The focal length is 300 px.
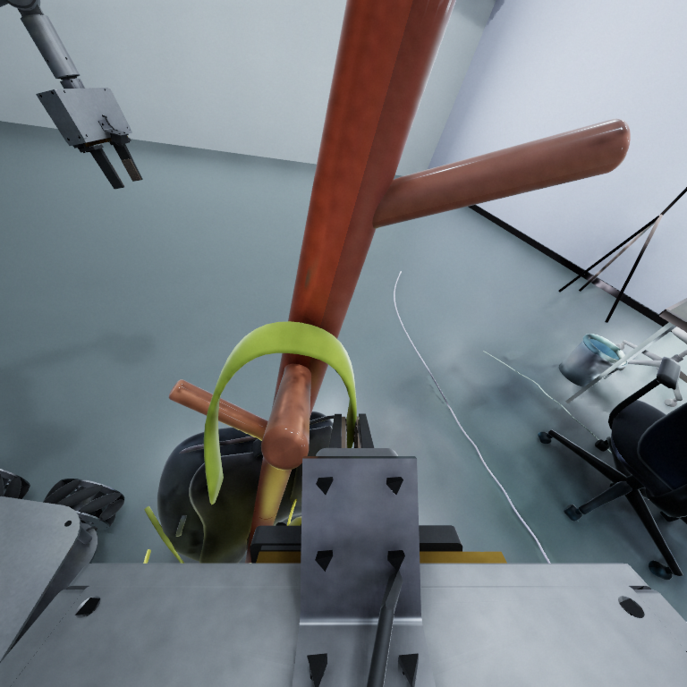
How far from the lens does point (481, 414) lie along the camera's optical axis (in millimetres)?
1654

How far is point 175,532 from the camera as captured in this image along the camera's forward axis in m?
0.456

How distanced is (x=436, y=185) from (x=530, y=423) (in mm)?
1966

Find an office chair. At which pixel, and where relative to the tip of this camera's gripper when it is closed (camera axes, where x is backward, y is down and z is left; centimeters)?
[656,467], offset (-93.3, 40.8, -115.8)

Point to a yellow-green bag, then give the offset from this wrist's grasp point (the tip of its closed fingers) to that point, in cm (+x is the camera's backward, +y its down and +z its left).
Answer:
[258, 342], offset (3.2, -5.3, 4.4)

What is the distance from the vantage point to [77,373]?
1.223 meters

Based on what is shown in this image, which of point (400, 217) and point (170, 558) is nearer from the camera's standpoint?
point (400, 217)

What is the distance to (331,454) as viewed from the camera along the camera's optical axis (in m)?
0.079

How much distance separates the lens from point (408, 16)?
84 millimetres

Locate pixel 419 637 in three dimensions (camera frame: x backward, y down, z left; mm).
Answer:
(-63, 62, -16)

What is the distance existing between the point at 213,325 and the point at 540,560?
181.4cm

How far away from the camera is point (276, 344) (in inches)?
5.38

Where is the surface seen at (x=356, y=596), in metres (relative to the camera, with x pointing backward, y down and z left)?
(-0.067, 0.057, -0.003)

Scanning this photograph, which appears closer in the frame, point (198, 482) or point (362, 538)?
point (362, 538)

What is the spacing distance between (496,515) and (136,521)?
4.426ft

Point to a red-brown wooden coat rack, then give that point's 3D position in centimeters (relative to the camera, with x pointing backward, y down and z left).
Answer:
[372,90], at (-9.5, -8.0, -0.9)

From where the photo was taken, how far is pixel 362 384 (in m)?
1.585

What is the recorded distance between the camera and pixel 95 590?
73 mm

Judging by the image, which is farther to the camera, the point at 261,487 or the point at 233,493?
the point at 233,493

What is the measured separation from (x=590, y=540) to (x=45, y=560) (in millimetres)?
1864
